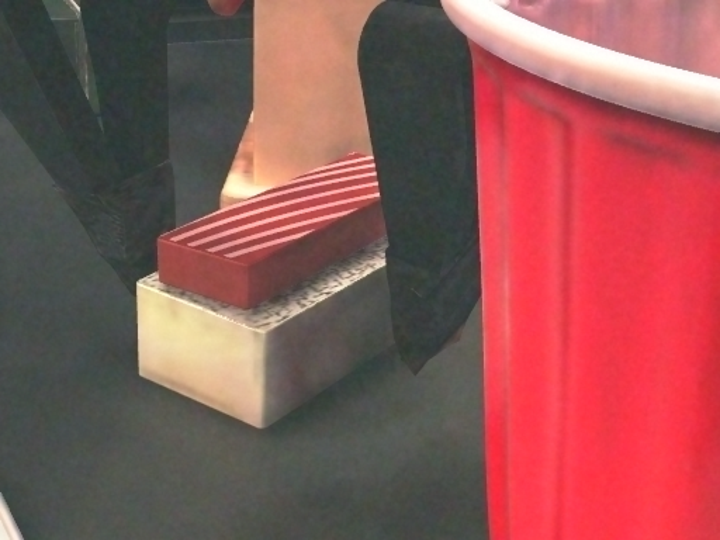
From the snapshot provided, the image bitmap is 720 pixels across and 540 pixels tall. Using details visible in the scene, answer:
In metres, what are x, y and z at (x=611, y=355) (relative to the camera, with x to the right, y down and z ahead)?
(0.021, 0.007, 0.113)

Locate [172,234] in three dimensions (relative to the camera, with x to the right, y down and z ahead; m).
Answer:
(-0.039, -0.007, 0.273)

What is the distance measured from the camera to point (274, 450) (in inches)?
10.20

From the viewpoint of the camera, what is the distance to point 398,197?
0.23 m

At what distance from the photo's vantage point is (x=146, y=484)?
24.6 cm

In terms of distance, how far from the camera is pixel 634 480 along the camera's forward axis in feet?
0.38

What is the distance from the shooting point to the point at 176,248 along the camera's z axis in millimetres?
268

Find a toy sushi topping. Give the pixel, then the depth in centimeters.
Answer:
(314, 214), 28.7 centimeters

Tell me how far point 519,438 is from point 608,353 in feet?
0.07

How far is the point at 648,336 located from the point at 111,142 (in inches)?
7.96

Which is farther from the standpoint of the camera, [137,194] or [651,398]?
[137,194]

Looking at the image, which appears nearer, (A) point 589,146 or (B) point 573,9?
(A) point 589,146

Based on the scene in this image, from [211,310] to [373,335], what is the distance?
4.5cm

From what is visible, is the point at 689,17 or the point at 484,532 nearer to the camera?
the point at 689,17

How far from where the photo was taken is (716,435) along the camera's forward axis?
10.7cm

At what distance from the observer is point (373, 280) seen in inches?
11.37

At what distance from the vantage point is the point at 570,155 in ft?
0.36

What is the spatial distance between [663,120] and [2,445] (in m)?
0.19
